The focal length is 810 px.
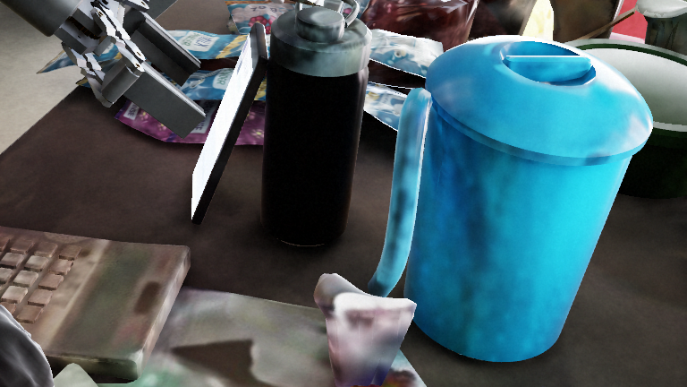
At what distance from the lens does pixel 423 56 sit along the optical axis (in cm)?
79.2

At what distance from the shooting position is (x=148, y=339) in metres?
0.518

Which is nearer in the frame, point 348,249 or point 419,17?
point 348,249

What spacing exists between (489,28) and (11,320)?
25.22 inches

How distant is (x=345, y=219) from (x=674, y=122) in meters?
0.312

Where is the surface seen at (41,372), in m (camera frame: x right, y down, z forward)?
(-0.157, 0.093, 0.422)

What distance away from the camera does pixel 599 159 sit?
45.2 cm

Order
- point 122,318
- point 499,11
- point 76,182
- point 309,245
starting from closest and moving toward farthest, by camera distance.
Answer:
point 122,318
point 309,245
point 76,182
point 499,11

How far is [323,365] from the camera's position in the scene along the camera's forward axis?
0.536 metres

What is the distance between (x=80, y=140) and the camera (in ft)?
2.421

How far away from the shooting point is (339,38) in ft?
1.804

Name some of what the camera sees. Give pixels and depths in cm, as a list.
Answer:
- mobile phone [228,117]: 61.5 cm
- dark bottle [314,150]: 58.4 cm

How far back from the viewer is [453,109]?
46.8 cm

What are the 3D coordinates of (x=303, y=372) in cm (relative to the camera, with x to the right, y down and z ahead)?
(-2.6, 11.7, 53.1)

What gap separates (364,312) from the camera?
47.4 cm

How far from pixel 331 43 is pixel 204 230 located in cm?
19.5

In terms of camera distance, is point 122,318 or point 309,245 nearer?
point 122,318

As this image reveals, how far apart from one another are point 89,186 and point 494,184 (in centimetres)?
36.6
